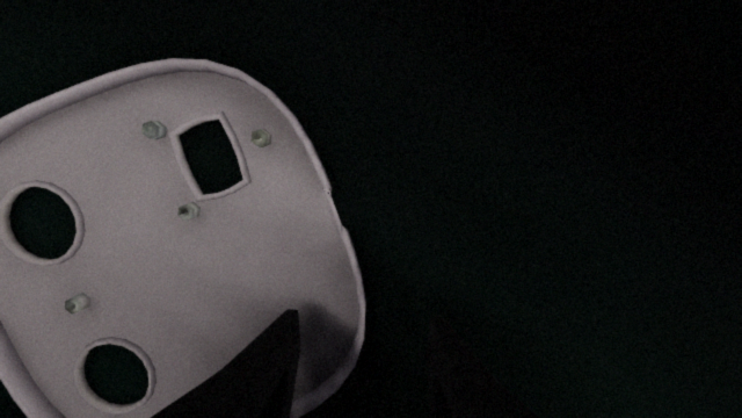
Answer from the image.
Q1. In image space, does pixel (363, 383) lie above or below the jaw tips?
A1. Below.

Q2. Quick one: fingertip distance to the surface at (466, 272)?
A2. Approx. 3.5 centimeters.

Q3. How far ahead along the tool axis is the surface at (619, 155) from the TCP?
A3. Approx. 2.8 centimeters.

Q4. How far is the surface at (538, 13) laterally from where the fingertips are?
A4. 4.7 centimeters right.

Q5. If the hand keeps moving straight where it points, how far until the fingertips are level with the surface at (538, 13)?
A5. Approx. 4.1 centimeters.

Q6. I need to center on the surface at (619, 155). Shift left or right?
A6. Right.

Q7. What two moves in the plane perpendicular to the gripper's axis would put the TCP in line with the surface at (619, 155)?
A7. 7.3 centimeters right / 4.1 centimeters up.

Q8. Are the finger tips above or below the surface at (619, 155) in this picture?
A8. Below.

